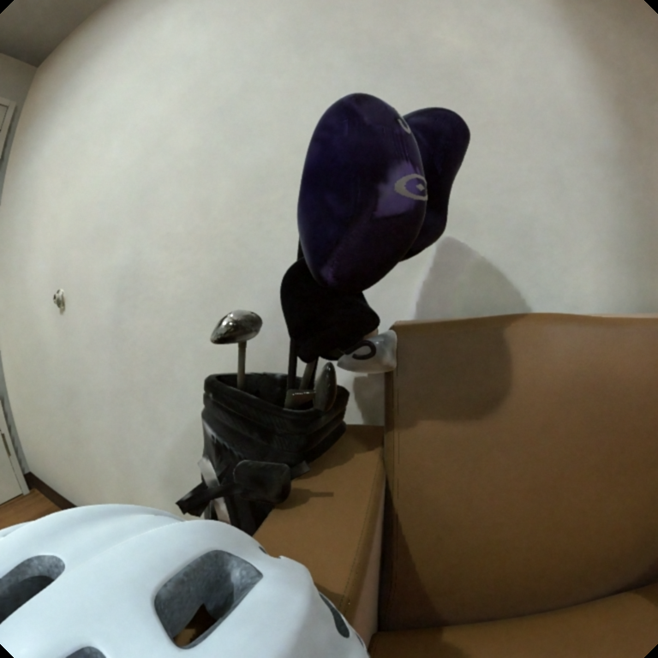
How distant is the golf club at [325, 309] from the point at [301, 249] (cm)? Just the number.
7.6

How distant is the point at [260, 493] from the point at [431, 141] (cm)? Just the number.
36.0

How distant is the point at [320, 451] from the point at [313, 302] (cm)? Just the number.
17.2

